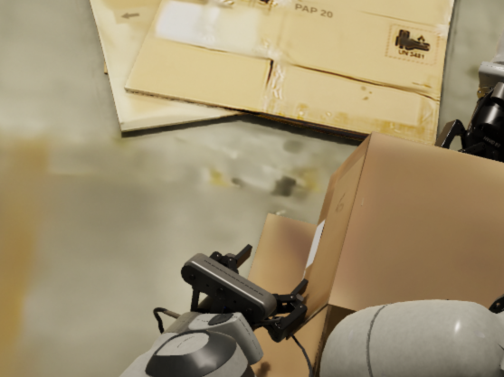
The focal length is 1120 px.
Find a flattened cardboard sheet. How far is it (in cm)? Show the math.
Position in the image: (283, 70)
Opposite edges: (155, 12), (443, 70)
Span in the image = sqrt((443 - 155)^2 + (70 - 12)^2) = 294 px
True span ≈ 52.2 cm
Depth = focal length * true span / span in the image = 1120 * 52.2 / 294 = 198.9 cm
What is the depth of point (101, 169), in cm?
182.0
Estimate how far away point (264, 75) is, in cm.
193.8
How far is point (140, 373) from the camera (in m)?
1.28
